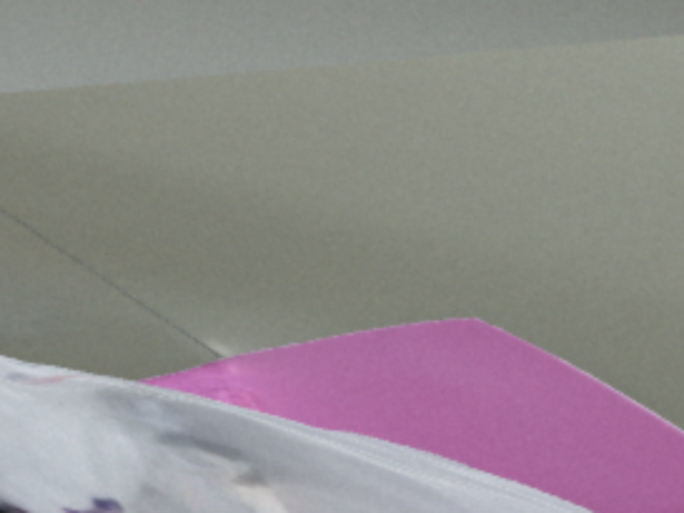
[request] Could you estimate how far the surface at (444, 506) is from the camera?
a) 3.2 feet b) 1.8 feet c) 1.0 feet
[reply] a
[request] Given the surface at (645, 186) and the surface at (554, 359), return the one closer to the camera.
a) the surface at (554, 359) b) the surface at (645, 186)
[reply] a
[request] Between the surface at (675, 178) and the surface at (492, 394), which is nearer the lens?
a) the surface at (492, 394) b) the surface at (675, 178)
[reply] a
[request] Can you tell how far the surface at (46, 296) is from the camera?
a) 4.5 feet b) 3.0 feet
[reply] a
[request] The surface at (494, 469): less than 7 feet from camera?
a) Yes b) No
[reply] a
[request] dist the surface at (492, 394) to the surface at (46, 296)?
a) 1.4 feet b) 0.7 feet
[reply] b
